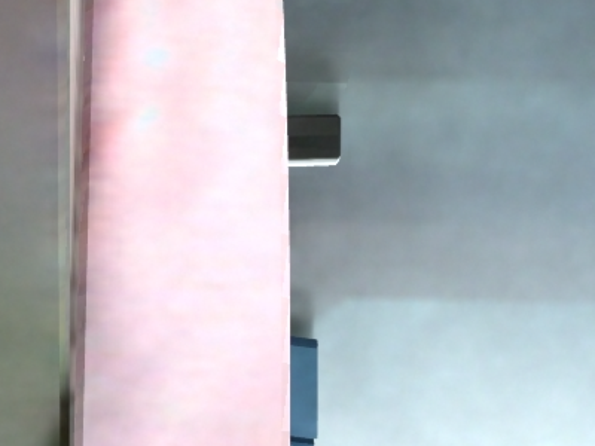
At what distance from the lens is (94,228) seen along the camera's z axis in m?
0.203

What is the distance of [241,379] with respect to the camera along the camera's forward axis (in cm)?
20.0

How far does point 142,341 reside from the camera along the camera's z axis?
7.87 inches

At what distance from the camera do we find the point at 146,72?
0.697 ft

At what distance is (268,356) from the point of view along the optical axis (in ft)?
0.658

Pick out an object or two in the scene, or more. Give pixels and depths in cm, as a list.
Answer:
- pinkish flange ring (164, 0): 21.8 cm

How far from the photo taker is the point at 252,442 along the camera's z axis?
19.8 cm

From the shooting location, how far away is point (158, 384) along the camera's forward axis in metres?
0.199
